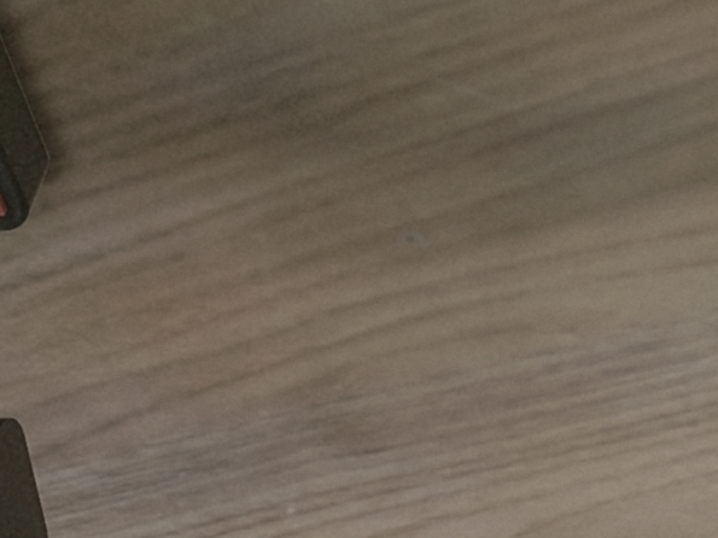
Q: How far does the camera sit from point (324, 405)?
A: Approximately 262 millimetres
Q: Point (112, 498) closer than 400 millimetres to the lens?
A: Yes
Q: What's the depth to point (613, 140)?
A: Approximately 211 millimetres
